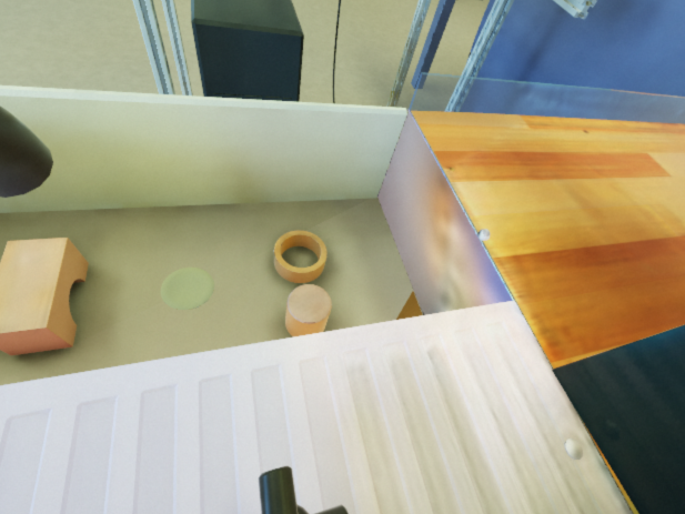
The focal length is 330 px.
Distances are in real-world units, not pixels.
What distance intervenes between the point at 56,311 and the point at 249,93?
500 mm

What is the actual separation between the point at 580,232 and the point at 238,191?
252 millimetres

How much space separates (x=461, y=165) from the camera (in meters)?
0.225

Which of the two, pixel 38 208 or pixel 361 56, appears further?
pixel 361 56

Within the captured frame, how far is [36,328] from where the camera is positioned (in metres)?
0.182

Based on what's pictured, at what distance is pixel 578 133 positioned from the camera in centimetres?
28.4

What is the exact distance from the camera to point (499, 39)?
742 mm

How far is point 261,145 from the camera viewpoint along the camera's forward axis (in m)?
0.249

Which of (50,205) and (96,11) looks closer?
(50,205)

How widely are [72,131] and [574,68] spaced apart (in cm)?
73.3

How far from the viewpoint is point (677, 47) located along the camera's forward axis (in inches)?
17.27

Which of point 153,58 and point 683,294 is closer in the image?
point 683,294

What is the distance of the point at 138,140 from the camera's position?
0.740 feet

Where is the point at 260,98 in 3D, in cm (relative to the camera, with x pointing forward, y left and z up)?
(59.4, 13.9, 27.7)

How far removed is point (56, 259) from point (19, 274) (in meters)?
0.017

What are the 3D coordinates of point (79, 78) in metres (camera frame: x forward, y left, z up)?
(1.037, 0.769, 0.528)

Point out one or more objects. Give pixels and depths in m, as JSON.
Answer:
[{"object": "wooden ring", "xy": [320, 250], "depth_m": 0.261}, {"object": "short cylinder", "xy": [304, 303], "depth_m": 0.214}, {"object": "pale wooden arch", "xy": [29, 320], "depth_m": 0.183}]

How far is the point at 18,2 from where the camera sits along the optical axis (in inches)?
47.29
